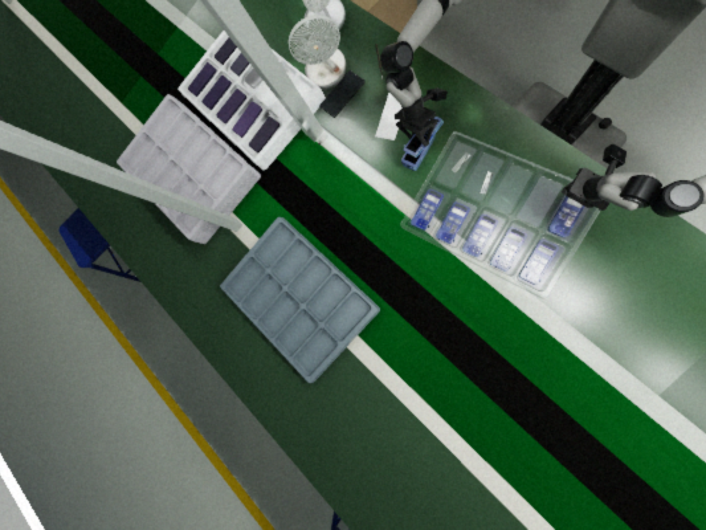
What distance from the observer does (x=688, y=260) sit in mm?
1040

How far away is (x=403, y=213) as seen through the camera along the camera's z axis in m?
1.199

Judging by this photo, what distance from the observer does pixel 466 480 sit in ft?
3.578

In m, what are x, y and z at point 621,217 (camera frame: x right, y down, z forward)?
(0.753, -0.132, 1.079)

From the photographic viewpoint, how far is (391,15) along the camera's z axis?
1796mm

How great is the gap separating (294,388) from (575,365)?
853mm

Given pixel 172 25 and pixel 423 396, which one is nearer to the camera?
pixel 423 396

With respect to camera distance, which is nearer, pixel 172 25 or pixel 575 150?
pixel 575 150

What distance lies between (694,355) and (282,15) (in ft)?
5.596

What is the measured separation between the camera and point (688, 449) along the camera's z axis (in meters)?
1.002

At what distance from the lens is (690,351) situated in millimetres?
1020

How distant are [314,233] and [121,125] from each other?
3.332 feet

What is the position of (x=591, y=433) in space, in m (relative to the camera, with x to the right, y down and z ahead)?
(0.651, 0.467, 1.044)

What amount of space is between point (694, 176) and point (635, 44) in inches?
46.35

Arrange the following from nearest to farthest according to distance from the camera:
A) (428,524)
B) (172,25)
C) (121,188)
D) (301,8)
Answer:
(121,188) < (428,524) < (301,8) < (172,25)

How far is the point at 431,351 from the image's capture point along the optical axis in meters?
1.143

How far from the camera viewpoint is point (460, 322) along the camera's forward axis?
113.4 centimetres
